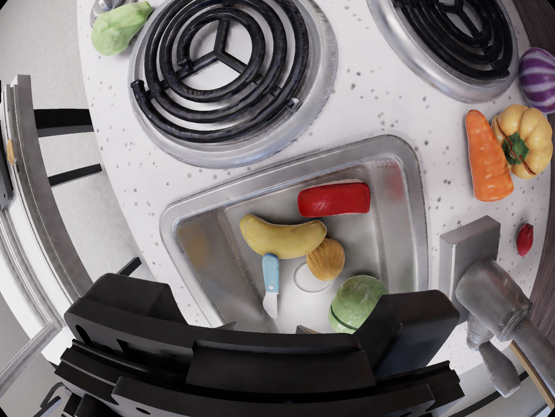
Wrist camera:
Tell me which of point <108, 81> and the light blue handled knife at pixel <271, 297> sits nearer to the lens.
point <108, 81>

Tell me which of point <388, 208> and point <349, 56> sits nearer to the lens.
point <349, 56>

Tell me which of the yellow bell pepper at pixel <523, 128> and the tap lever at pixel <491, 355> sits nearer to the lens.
yellow bell pepper

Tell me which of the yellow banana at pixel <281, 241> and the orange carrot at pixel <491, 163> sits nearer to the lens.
orange carrot

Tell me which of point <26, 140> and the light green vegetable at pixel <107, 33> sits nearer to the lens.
light green vegetable at pixel <107, 33>

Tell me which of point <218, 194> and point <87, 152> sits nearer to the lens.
point <218, 194>

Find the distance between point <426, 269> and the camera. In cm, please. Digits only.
14.7

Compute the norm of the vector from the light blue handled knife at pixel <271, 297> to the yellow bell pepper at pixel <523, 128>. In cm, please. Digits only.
25.4

